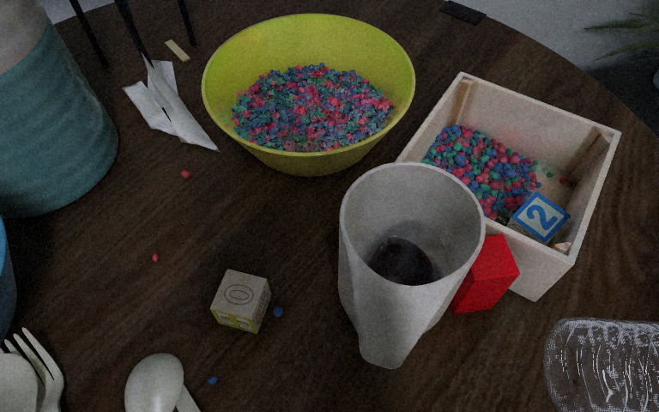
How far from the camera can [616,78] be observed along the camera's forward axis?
1.13 m

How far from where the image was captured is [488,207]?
1.160ft

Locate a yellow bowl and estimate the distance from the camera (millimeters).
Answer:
[294, 50], 421 millimeters

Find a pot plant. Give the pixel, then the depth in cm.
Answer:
(646, 27), 91.9 cm

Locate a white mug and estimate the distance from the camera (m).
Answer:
(442, 233), 0.291 m

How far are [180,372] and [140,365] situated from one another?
28mm

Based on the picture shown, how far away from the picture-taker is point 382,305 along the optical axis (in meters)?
0.22

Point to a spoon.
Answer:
[146,384]

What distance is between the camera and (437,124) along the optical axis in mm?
363

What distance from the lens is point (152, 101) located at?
42.6cm

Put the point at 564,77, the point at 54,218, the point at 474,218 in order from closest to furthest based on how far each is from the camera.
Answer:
1. the point at 474,218
2. the point at 54,218
3. the point at 564,77

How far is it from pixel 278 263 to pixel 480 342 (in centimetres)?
15.7

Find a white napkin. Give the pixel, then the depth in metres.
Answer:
[184, 125], 0.394 metres

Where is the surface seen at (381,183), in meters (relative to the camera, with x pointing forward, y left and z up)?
(0.269, -0.032, 0.014)

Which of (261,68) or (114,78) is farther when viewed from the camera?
(114,78)

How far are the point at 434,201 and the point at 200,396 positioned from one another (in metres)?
0.20

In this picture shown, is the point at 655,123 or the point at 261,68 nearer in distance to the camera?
the point at 261,68

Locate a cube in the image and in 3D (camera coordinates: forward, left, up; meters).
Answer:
(250, 293), at (0.291, 0.053, -0.058)

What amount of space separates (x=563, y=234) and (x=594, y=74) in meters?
1.06

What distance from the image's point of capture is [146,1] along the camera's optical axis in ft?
1.78

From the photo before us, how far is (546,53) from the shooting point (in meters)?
0.48

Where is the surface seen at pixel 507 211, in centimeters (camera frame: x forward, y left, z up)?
(35.2, -14.4, -0.5)

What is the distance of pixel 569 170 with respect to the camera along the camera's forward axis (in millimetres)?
372
